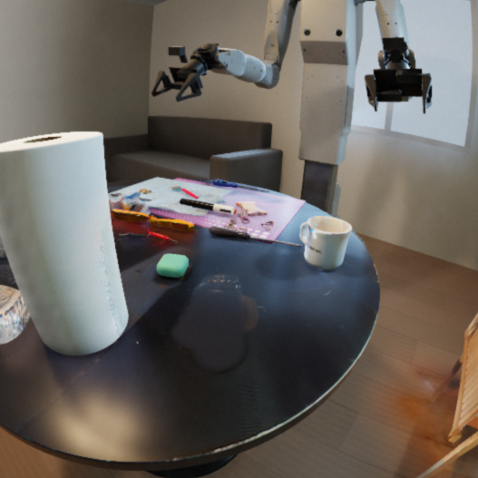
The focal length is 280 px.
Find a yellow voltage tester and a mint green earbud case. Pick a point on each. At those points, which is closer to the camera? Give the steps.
Yellow voltage tester: pixel (135, 216), depth ≈ 59.4 cm
Mint green earbud case: pixel (174, 261), depth ≈ 43.0 cm
Comparison: 43.0 < 59.4
Closer to the camera: mint green earbud case
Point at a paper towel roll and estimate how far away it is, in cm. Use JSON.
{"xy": [70, 258], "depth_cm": 21.9}
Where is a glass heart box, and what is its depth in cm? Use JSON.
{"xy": [5, 336], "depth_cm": 23.5}
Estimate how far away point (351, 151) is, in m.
2.301
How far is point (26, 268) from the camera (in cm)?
20.4
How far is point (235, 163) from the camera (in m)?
2.152
